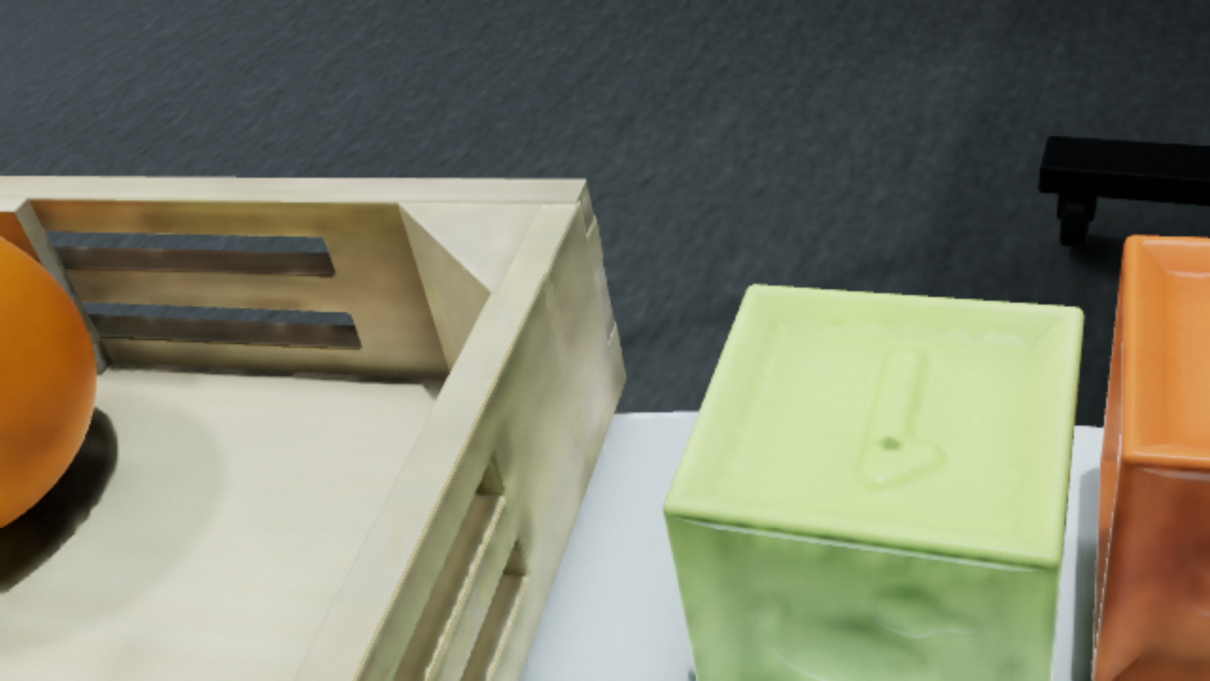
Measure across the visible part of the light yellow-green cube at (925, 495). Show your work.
Physical size ≈ 5.4 cm
Edge pixels: (673, 478), (1067, 506)
Size in the image = √((1067 − 673)² + (506 − 478)²) = 395 px
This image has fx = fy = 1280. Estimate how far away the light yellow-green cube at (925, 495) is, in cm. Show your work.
Depth = focal length × physical size ÷ size in the image = 1280 × 5.4 ÷ 395 = 17.5 cm
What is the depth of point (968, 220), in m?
1.558
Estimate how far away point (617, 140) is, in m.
1.839
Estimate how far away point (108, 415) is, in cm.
29.8
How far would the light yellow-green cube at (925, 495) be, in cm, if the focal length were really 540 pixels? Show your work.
Depth = focal length × physical size ÷ size in the image = 540 × 5.4 ÷ 395 = 7.4 cm
